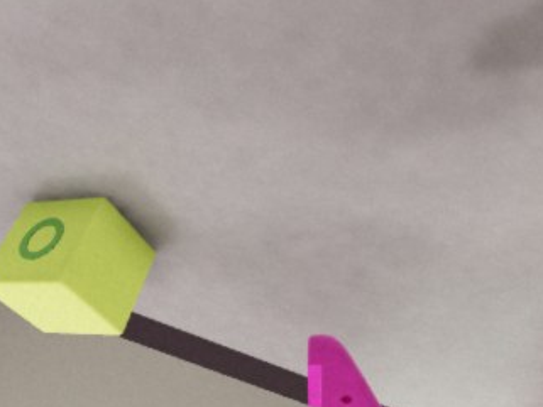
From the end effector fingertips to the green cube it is 7.4 centimetres.
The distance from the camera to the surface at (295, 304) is 20.7 centimetres.
